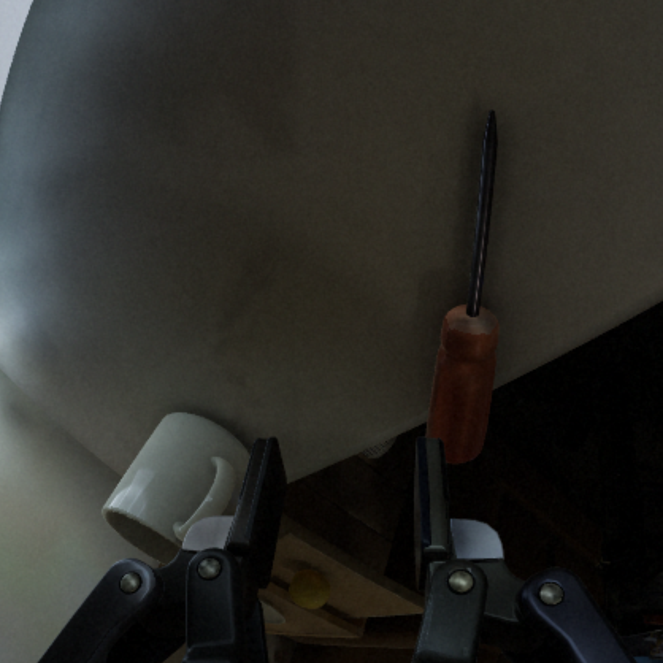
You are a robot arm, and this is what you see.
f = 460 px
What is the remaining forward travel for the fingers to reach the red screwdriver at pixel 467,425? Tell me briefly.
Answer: 7.1 cm along the approach axis.
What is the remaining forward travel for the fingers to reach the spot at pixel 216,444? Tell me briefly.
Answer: 13.1 cm along the approach axis.
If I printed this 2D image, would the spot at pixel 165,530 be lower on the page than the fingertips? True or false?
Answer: True.
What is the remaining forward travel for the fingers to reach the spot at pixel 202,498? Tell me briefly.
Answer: 8.9 cm along the approach axis.
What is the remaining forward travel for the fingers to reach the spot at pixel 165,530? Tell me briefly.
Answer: 5.7 cm along the approach axis.
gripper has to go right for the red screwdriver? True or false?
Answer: true
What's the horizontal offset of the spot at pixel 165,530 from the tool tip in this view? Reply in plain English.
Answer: Roughly 13.2 cm to the left for the spot at pixel 165,530.
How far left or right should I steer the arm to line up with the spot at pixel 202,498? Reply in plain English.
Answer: Roughly 11.5 cm to the left for the spot at pixel 202,498.
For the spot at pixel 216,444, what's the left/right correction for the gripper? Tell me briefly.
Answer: Should be 11.3 cm to the left.
